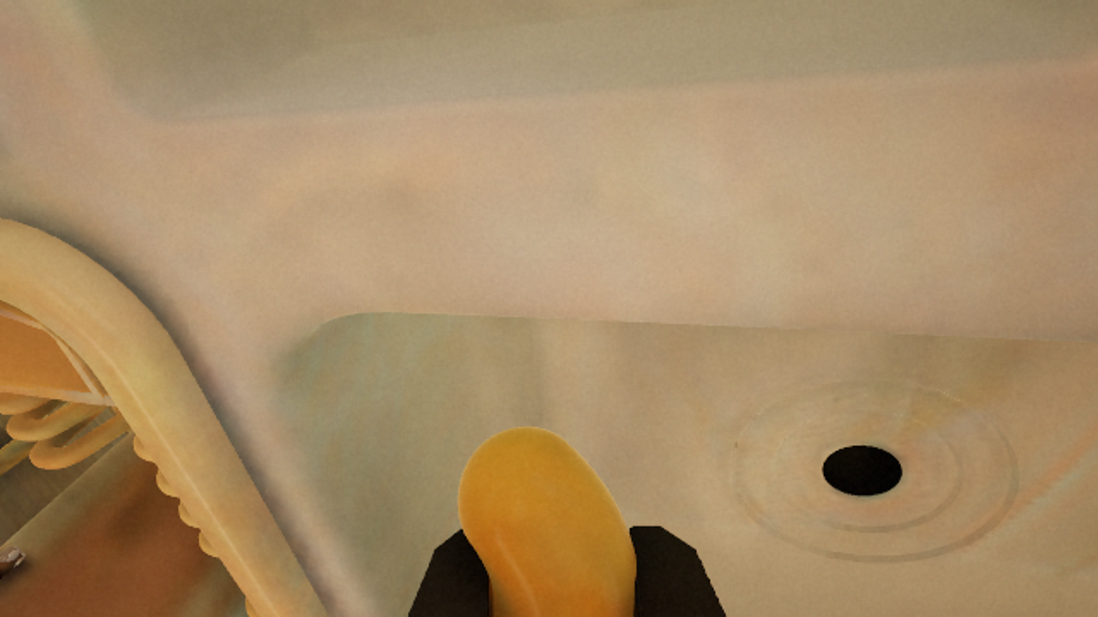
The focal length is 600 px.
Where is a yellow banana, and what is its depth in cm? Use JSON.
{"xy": [584, 542], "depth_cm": 8.8}
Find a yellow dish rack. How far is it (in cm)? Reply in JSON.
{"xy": [96, 319], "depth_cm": 7.6}
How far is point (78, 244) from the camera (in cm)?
8.0
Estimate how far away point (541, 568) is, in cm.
8.7
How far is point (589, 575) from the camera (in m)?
0.089
